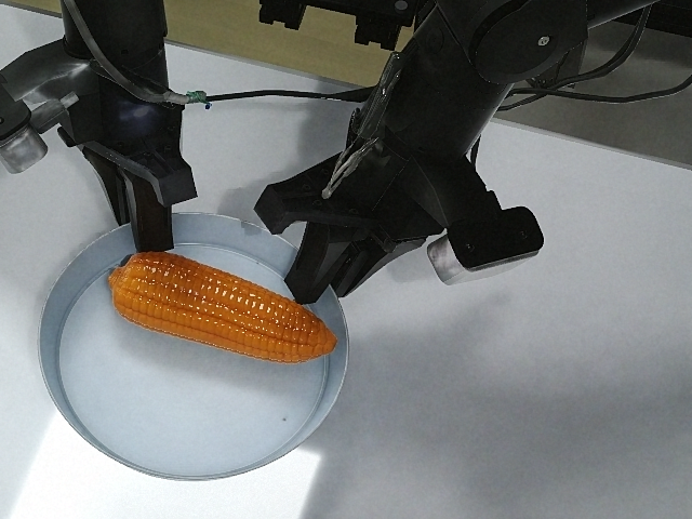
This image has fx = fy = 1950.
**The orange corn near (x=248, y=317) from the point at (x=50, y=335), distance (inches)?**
4.6 inches

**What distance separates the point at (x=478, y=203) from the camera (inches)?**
41.9 inches

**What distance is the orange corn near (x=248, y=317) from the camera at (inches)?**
43.8 inches

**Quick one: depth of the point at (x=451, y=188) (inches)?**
41.5 inches

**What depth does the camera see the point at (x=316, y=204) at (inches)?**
42.1 inches

